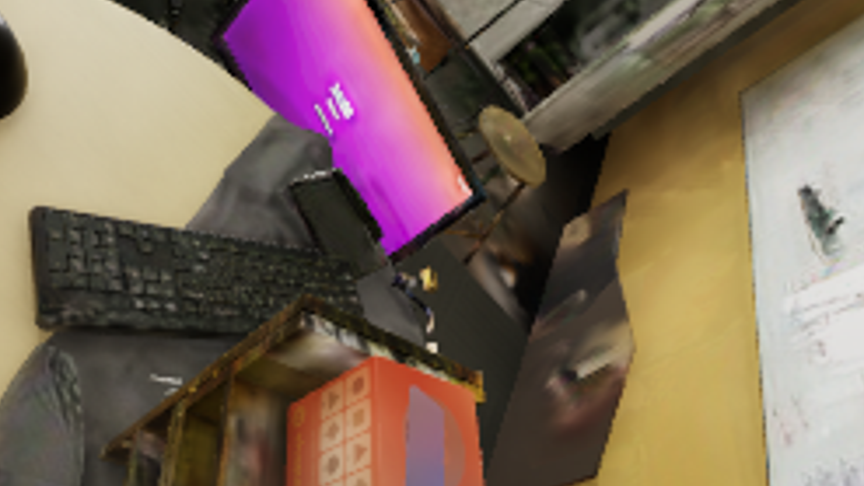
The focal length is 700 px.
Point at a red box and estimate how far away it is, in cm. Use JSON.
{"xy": [376, 470], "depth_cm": 42.5}
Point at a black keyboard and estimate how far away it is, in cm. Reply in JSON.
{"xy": [169, 288], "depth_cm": 79.9}
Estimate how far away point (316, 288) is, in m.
0.956
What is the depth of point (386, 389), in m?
0.456
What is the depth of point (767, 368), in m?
1.645
